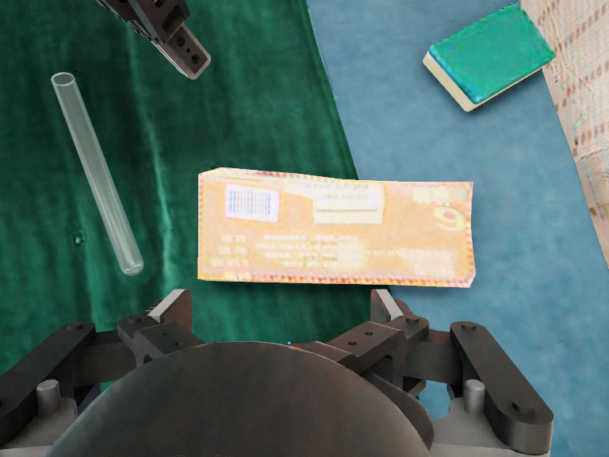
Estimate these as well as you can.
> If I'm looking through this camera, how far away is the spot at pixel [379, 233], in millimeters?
324 mm
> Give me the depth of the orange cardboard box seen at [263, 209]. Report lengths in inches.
12.8 in
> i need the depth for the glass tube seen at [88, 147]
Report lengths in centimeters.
35.9 cm
